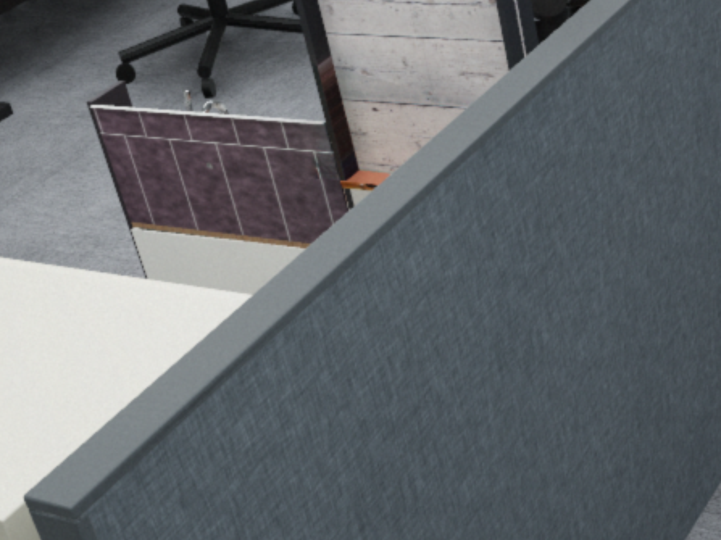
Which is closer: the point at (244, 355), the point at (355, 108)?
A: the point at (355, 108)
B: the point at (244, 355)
B

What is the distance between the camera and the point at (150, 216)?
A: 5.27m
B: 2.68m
B

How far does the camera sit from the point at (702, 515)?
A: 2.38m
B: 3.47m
A

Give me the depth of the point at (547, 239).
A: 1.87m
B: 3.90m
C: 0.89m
A

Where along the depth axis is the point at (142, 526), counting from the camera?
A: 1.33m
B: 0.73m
A

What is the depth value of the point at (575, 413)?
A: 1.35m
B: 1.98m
B

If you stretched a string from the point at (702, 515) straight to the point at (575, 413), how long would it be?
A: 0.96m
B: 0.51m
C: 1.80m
B

